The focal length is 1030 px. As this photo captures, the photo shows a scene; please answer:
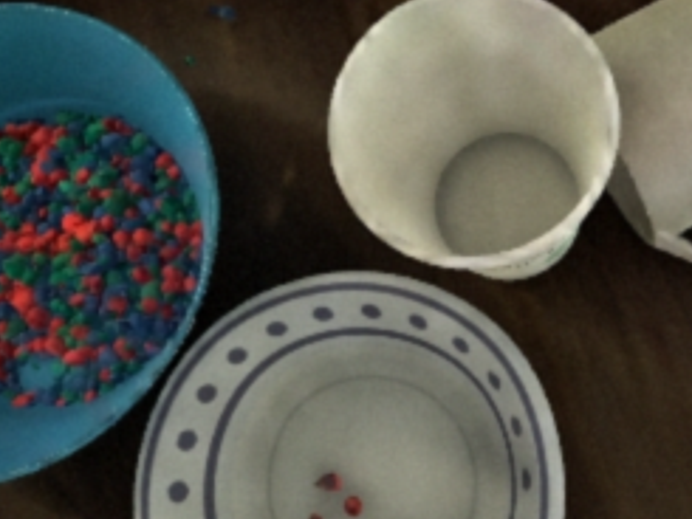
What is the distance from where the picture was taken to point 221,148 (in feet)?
1.471

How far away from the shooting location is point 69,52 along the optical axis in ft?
1.374

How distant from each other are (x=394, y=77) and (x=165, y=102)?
0.343 ft

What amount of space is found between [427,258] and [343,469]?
0.139m

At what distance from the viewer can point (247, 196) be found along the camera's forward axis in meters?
0.442

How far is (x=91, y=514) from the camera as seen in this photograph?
433 millimetres

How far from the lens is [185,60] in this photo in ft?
1.510

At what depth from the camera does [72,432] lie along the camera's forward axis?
39.0 centimetres

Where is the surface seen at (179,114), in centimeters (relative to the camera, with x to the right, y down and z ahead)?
(-6.1, -5.5, 39.6)

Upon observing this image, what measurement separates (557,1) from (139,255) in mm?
201

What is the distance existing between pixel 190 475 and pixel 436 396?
0.309 ft

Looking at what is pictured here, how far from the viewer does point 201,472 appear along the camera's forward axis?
0.401 meters

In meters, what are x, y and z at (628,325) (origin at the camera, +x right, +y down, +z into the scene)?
(0.110, 0.026, 0.393)

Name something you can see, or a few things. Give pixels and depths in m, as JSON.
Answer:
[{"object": "paper cup", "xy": [470, 142], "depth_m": 0.414}]

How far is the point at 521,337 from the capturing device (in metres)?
0.403

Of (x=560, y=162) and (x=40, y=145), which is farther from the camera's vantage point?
(x=40, y=145)

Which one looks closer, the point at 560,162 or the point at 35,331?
the point at 560,162
